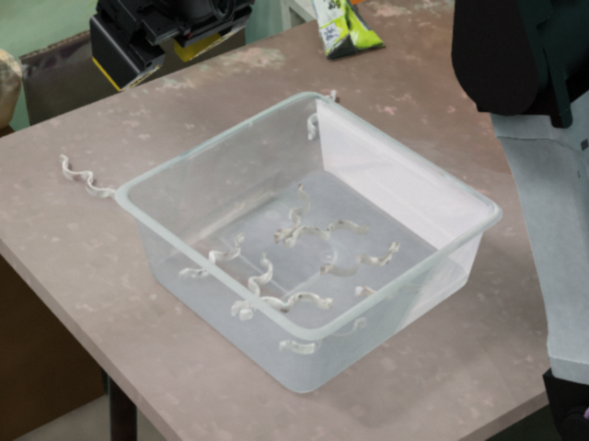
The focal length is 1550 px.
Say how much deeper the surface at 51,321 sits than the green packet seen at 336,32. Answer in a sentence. It's 0.42 metres deeper.
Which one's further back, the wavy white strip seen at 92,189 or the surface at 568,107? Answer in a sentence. The wavy white strip seen at 92,189 is more distant.
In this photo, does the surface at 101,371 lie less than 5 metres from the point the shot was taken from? Yep
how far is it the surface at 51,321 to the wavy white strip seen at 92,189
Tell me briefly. Just about 0.65 metres.
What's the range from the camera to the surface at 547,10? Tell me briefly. Roughly 0.90 metres.
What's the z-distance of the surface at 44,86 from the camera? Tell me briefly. 1.98 metres from the camera.
